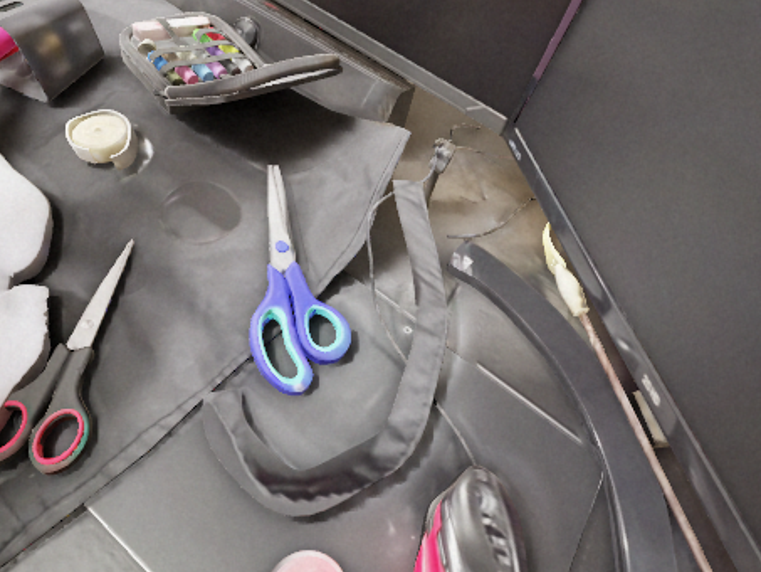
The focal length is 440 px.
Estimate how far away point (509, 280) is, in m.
0.43
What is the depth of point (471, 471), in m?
0.31
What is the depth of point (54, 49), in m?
0.41
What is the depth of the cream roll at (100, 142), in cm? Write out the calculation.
Real size ≈ 5.1 cm
Opposite edges: (77, 153), (132, 128)
Apparent size = sqrt((132 - 77)^2 + (153 - 128)^2) = 60 px
Distance = focal length * real size / apparent size = 440 * 5.1 / 60 = 37.4 cm
